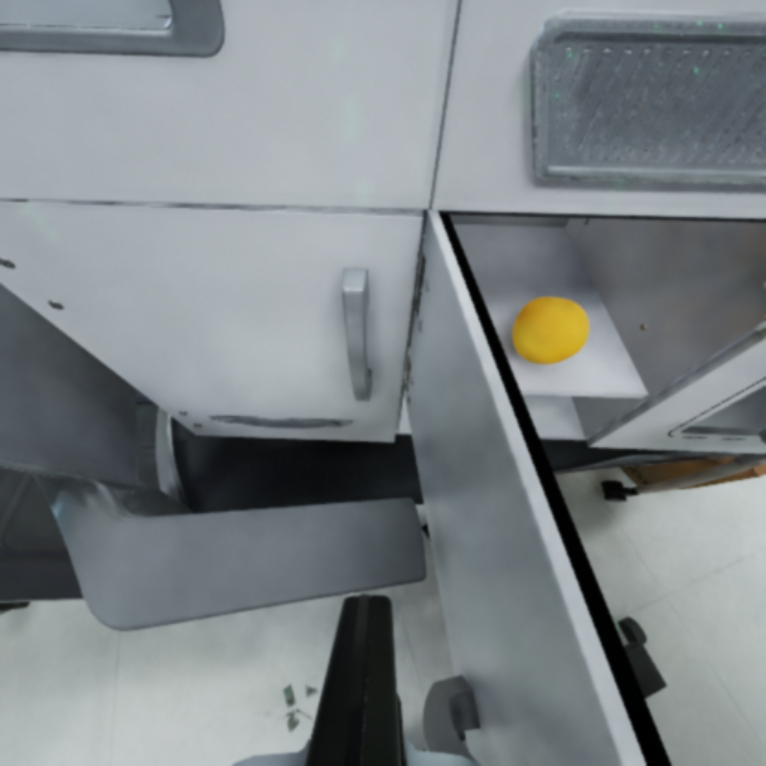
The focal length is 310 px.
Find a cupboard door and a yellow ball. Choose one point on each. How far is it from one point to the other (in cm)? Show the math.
Cupboard door: at (302, 331), depth ~ 21.8 cm
Yellow ball: at (549, 343), depth ~ 27.8 cm
Difference in the image plane ~ 20.6 cm
Depth difference = 27.8 - 21.8 = 6.0 cm
Straight-line distance = sqrt(difference in the image plane**2 + depth difference**2) = sqrt(20.6**2 + 6.0**2) = 21.5 cm
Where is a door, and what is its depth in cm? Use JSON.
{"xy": [515, 518], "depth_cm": 8.8}
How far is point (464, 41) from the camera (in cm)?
9.9
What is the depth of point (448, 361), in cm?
14.0
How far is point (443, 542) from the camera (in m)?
0.190
